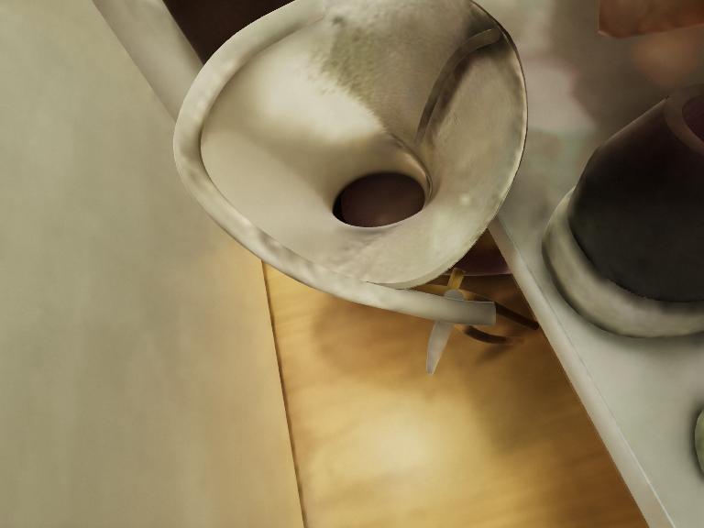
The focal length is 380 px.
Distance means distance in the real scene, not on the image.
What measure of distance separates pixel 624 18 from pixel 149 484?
0.204 meters

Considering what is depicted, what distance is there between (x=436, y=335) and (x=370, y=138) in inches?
6.78

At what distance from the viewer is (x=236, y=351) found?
291 mm

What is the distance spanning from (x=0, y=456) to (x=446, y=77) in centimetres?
22.2

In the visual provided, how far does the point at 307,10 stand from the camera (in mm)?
164

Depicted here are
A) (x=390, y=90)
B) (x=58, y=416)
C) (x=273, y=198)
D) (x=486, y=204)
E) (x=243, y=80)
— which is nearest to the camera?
(x=58, y=416)

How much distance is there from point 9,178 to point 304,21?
129 millimetres

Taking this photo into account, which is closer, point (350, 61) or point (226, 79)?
point (226, 79)

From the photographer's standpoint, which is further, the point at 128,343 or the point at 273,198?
the point at 273,198

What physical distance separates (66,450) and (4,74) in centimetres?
13.6

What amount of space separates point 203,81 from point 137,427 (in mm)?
147

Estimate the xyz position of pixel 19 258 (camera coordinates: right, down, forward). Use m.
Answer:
(-0.108, -0.002, 0.123)

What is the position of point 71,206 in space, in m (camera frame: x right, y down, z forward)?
(-0.115, -0.024, 0.155)

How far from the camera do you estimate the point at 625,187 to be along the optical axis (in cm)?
12.6

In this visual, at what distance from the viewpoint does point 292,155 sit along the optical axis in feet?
0.779

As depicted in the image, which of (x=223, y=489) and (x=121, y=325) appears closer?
(x=121, y=325)

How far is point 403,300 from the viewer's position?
0.172 meters

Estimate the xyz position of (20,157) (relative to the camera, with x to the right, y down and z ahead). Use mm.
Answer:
(-119, -38, 136)

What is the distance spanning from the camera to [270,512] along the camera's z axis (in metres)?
0.264

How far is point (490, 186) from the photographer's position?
6.27 inches

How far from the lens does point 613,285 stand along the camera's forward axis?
14.6 cm

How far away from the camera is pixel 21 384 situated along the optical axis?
0.111m

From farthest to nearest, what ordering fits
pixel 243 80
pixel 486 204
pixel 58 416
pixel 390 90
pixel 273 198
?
pixel 390 90, pixel 273 198, pixel 243 80, pixel 486 204, pixel 58 416
